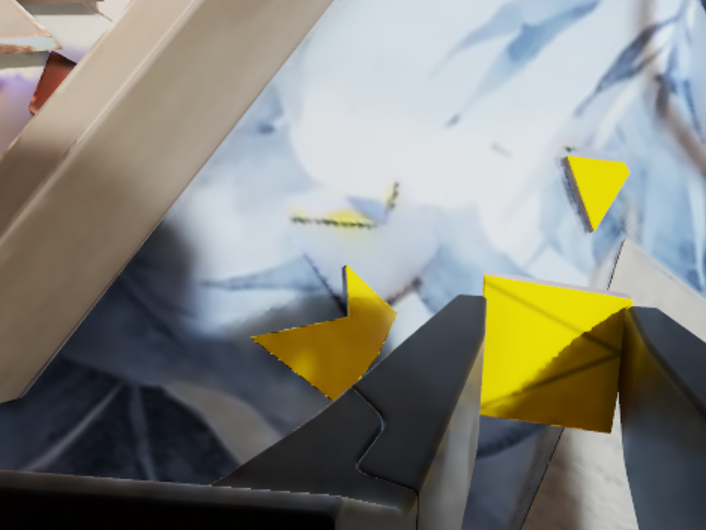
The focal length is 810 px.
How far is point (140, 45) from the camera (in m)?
0.121
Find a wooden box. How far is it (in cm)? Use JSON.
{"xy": [218, 6], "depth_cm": 13.5}
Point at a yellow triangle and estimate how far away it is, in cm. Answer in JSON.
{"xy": [595, 179], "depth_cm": 22.3}
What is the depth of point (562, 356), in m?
0.112
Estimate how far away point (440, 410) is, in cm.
7.6
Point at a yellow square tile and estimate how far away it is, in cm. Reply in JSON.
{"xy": [544, 380], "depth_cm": 11.3}
